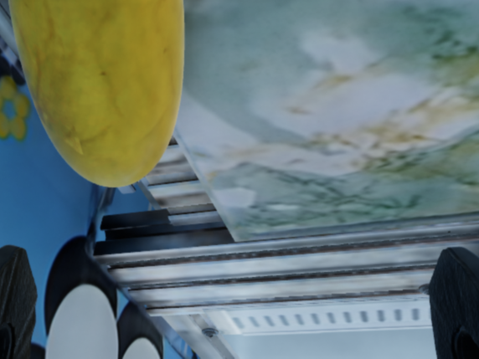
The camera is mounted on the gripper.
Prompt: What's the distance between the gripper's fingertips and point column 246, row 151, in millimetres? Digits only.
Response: 148

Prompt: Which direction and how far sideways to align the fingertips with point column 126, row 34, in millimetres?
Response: left by 28

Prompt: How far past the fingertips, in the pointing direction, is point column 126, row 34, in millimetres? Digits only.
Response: 67

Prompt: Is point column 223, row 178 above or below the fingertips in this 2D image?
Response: above

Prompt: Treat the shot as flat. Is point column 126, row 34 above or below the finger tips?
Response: above

